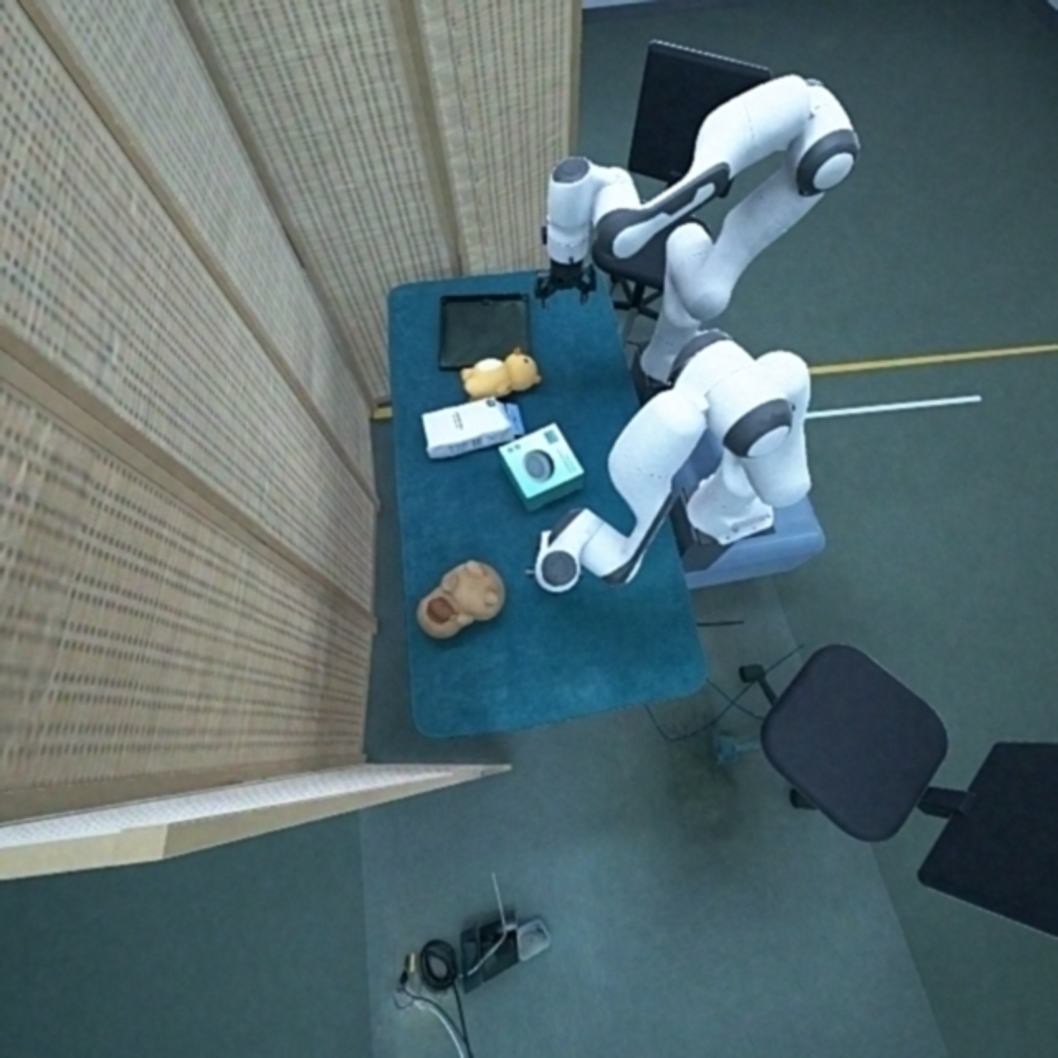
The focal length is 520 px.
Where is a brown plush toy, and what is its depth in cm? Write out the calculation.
Position in the image: (467, 586)
Endpoints: (416, 617), (502, 580)
Size in the image = √((502 - 416)² + (617 - 580)²) = 94 px
Actual size ≈ 21.8 cm
Depth = focal length × actual size / size in the image = 520 × 21.8 / 94 = 120.6 cm
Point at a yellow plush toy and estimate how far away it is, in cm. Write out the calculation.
Position in the image: (491, 374)
Endpoints: (464, 389), (535, 363)
Size in the image = √((535 - 464)² + (389 - 363)²) = 76 px
Actual size ≈ 21.8 cm
Depth = focal length × actual size / size in the image = 520 × 21.8 / 76 = 149.2 cm
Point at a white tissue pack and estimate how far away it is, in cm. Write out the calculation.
Position in the image: (486, 417)
Endpoints: (426, 438), (518, 414)
Size in the image = √((518 - 426)² + (438 - 414)²) = 95 px
Actual size ≈ 27.2 cm
Depth = focal length × actual size / size in the image = 520 × 27.2 / 95 = 148.9 cm
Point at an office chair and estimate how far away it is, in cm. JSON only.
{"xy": [835, 734], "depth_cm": 144.7}
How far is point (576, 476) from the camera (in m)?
1.347
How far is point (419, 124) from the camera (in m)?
1.379
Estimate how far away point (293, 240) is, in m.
1.580
